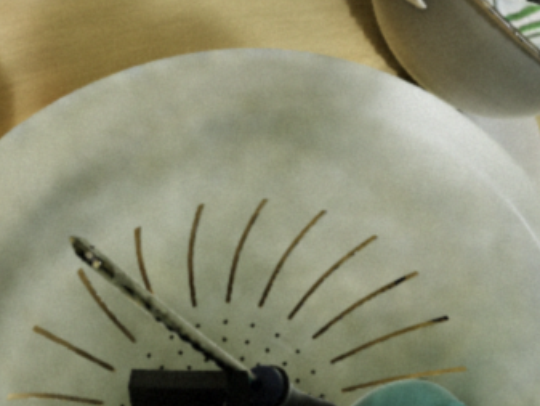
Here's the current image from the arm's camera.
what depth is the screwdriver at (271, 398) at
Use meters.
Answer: Looks like 0.171 m.
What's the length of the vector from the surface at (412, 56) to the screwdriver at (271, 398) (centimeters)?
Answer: They're about 27.6 cm apart.
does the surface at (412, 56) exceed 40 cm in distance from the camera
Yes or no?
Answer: no
